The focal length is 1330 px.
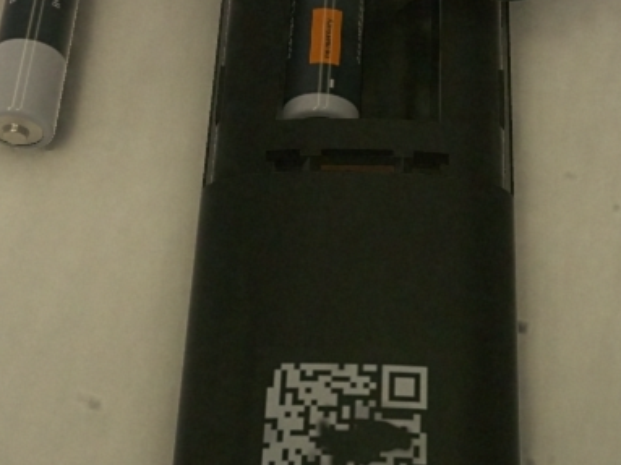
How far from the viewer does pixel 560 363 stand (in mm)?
168

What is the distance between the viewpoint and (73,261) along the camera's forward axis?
0.179 m

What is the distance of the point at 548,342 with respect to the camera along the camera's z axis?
6.68 inches

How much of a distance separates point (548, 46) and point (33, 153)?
75 mm

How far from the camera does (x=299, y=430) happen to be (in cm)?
14.9

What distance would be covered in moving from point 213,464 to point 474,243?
4.1 centimetres

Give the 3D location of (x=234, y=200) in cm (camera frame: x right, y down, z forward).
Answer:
(-0.9, -0.4, 16.6)

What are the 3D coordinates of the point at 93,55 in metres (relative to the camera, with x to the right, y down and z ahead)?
(-0.032, -0.026, 0.196)

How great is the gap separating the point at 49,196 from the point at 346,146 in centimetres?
4.4

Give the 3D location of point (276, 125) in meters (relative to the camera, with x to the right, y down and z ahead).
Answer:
(-0.004, -0.014, 0.171)

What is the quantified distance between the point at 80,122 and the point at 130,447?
0.163ft

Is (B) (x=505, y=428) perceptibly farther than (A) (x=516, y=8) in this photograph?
No

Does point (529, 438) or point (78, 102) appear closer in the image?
point (529, 438)

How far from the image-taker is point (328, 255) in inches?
6.27

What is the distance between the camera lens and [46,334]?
17.4cm

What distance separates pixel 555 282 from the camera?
17.4 centimetres

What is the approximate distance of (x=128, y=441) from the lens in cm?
16.7

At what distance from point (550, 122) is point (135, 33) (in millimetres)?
62

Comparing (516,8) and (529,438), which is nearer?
(529,438)

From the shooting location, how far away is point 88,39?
7.76 inches
